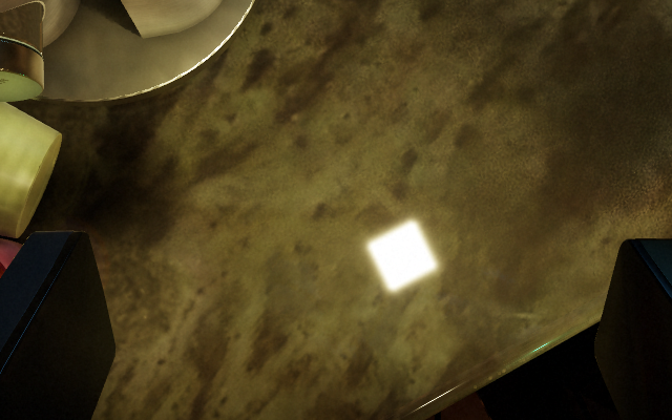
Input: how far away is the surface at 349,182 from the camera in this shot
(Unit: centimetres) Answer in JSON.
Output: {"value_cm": 36.8}
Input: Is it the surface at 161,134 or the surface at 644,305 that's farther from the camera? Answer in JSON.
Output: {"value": "surface at 161,134"}
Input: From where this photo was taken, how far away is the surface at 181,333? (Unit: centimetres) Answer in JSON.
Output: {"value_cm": 35.7}
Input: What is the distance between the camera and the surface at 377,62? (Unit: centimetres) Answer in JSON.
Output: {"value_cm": 36.8}
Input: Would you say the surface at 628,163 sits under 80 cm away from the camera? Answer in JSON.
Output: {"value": true}
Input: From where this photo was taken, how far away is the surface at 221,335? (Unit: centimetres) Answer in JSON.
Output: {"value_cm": 36.0}
